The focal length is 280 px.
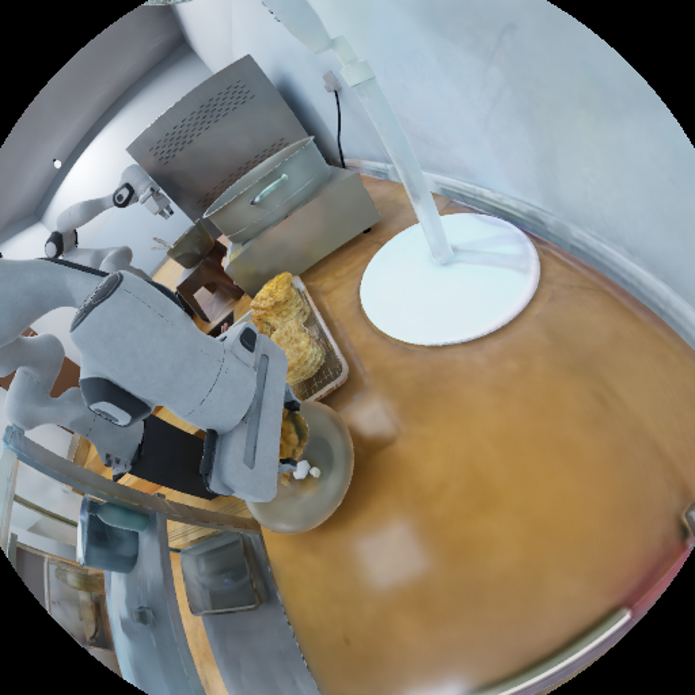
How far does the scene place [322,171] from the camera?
0.669 meters

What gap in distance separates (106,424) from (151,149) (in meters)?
1.182

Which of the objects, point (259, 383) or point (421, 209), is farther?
point (421, 209)

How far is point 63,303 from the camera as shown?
0.218 meters

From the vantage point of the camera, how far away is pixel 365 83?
0.255 metres

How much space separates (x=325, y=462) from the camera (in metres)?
0.419

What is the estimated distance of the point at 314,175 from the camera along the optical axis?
25.39 inches

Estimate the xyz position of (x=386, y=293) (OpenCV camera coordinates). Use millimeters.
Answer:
(79, -109, 550)

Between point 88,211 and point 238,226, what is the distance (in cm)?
78.7

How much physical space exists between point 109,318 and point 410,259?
0.543 meters

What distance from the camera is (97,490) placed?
12.10 inches

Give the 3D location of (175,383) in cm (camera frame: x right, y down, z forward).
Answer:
(-14.1, 3.0, 19.5)

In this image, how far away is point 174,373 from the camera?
0.190 m

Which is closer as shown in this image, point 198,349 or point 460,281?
point 198,349

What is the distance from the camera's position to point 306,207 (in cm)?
65.2

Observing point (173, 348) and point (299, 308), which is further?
point (299, 308)

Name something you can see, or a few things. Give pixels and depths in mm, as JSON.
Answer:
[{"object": "cooker", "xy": [285, 245], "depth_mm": 705}, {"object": "heart cake", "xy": [276, 295], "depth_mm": 607}, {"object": "white pedestal fan", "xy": [416, 289], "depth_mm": 510}, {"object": "square container", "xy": [234, 583], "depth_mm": 569}]

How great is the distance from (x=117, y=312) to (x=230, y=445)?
157 mm
